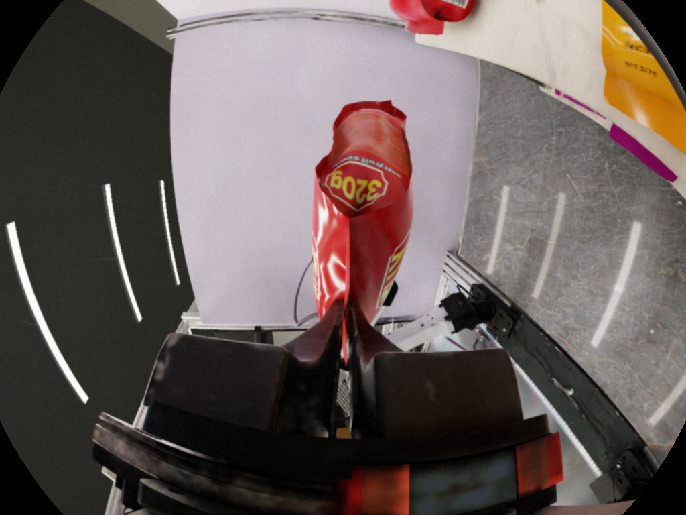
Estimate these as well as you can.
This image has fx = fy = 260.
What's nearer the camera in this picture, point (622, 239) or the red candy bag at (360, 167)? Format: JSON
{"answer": "red candy bag at (360, 167)"}

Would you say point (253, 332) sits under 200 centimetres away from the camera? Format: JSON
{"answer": true}

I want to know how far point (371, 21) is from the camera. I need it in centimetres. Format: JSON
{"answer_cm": 52.7}

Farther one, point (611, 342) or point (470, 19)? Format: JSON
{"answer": "point (611, 342)"}

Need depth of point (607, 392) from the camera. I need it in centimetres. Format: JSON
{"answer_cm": 25.5}

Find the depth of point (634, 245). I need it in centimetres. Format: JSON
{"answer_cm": 23.7}

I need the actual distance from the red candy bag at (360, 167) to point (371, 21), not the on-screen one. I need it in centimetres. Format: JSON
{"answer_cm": 75.6}

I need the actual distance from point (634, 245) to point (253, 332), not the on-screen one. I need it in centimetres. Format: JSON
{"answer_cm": 113.8}

